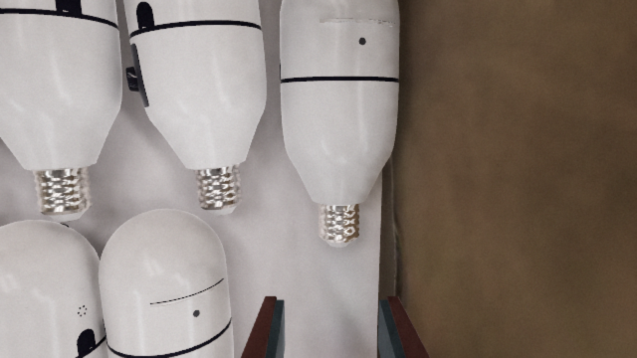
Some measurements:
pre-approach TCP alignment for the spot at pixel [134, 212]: Left: 11.5 cm; up: 1.2 cm.
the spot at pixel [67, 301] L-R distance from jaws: Left: 12.4 cm.
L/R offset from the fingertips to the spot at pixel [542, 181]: Right: 8.1 cm.
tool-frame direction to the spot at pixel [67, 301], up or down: Down.
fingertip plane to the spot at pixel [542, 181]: 1.5 cm.
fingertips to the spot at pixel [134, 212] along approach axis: 10.4 cm.
